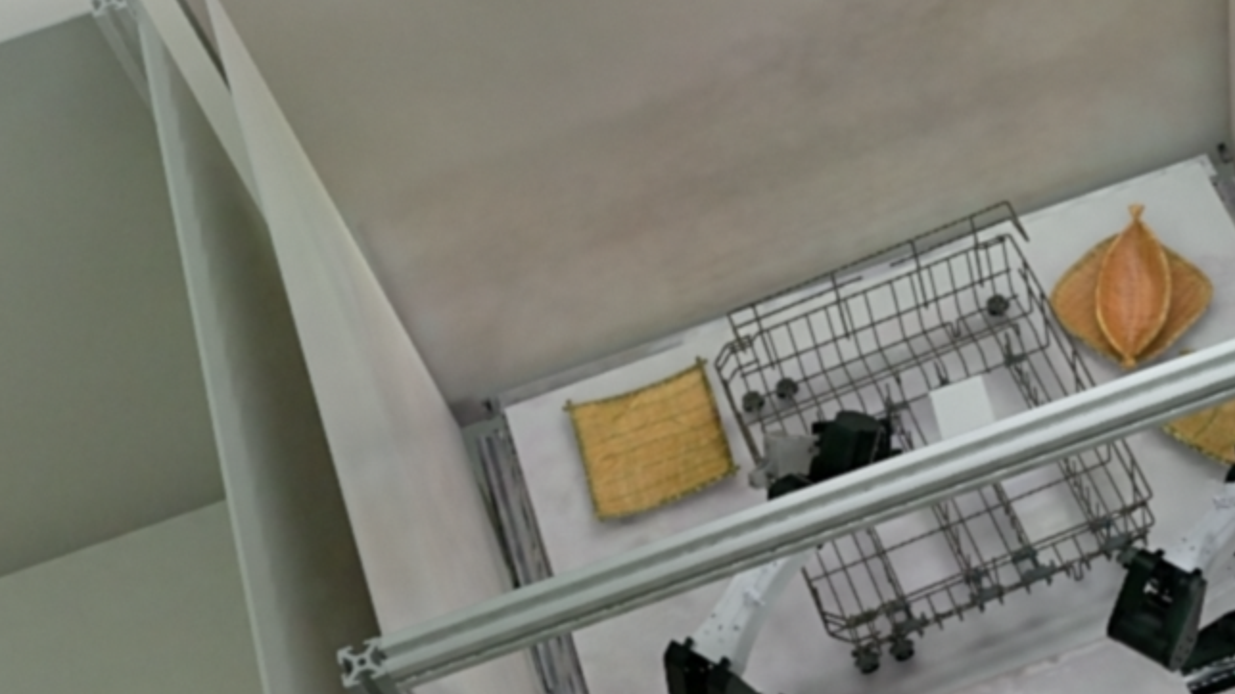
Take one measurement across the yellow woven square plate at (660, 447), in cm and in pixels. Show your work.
Real size ≈ 20.7 cm
Edges: (583, 461), (720, 418)
Size in the image = sqrt((720 - 583)^2 + (461 - 418)^2) = 144 px
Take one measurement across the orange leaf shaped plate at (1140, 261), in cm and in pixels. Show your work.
Real size ≈ 11.0 cm
Edges: (1095, 286), (1171, 286)
Size in the image = 1171 - 1095 = 76 px
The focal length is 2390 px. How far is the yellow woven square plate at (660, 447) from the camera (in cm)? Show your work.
Distance = focal length * real size / size in the image = 2390 * 20.7 / 144 = 343.6 cm
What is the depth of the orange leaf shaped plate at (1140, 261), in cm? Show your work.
Distance = focal length * real size / size in the image = 2390 * 11.0 / 76 = 345.9 cm
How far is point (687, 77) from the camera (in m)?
3.184
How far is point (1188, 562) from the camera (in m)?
2.821
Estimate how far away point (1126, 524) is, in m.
3.136
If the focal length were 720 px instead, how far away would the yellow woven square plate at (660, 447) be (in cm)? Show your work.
Distance = focal length * real size / size in the image = 720 * 20.7 / 144 = 103.5 cm
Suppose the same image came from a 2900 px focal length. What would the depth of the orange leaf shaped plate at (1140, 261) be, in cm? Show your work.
Distance = focal length * real size / size in the image = 2900 * 11.0 / 76 = 419.7 cm
